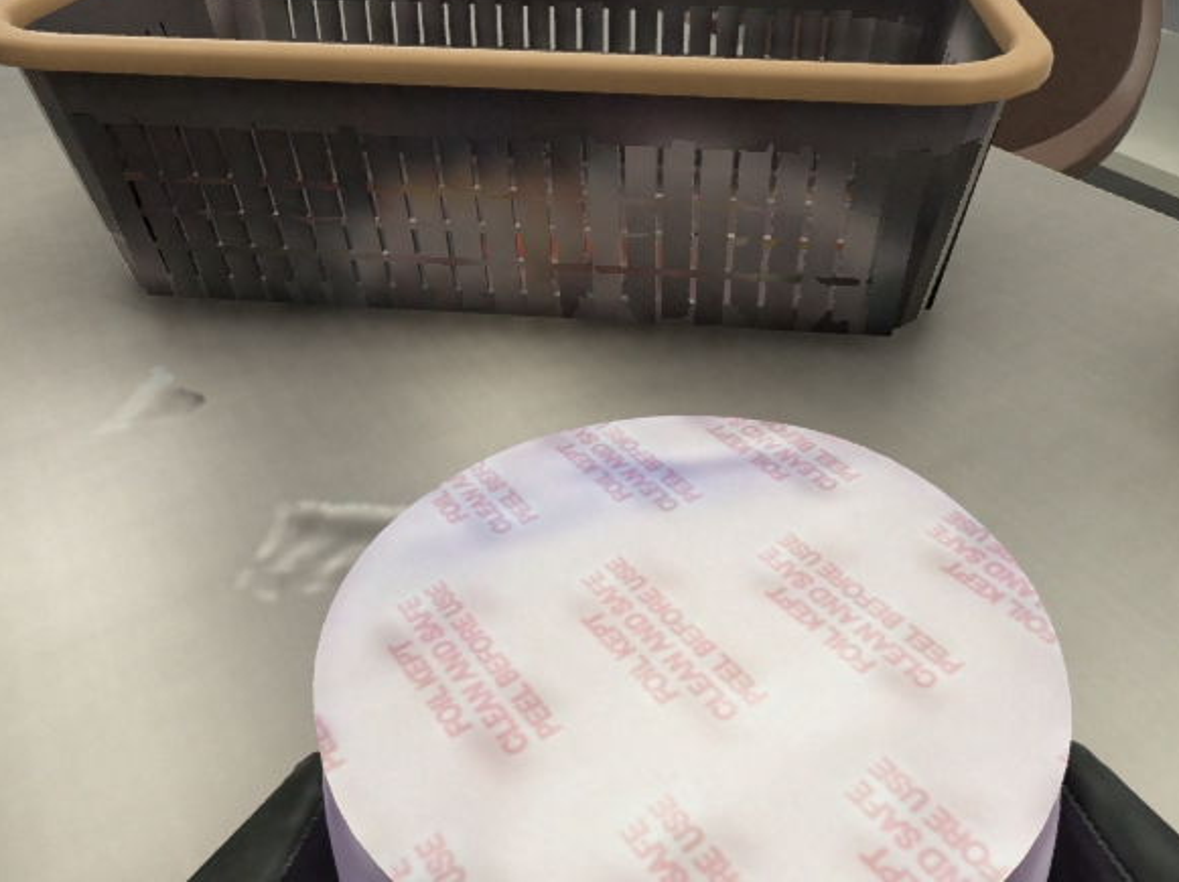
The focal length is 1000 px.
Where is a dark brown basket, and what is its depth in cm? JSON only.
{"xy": [695, 199], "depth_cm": 25.3}
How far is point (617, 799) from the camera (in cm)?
7.1
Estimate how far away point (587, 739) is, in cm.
7.5
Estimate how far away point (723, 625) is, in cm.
8.4
